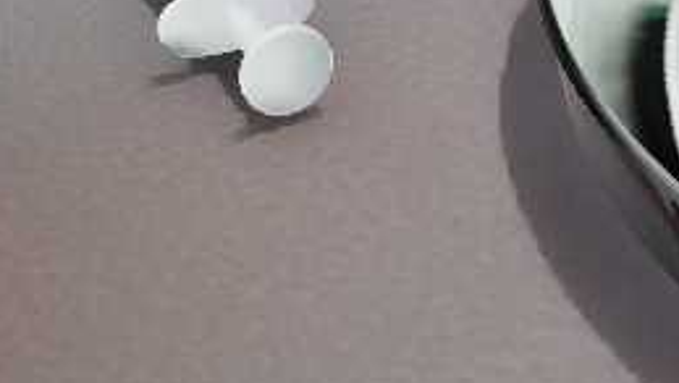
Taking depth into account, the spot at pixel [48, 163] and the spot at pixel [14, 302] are 0.021m apart.
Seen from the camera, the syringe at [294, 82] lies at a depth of 0.158m.
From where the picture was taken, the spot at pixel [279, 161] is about 0.155m away.
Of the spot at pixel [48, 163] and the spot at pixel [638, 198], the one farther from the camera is the spot at pixel [48, 163].
